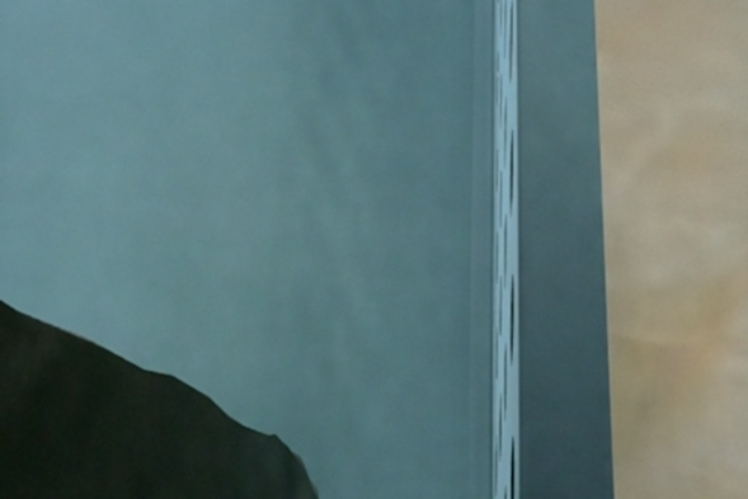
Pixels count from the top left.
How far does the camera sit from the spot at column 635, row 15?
339 mm
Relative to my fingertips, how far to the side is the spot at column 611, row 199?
28 mm right
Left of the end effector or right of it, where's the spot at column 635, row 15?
Right
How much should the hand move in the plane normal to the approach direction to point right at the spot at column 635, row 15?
38 mm right / 30 mm down
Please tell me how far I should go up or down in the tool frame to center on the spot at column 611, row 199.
70 mm down
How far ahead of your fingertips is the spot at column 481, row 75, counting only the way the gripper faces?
112 mm
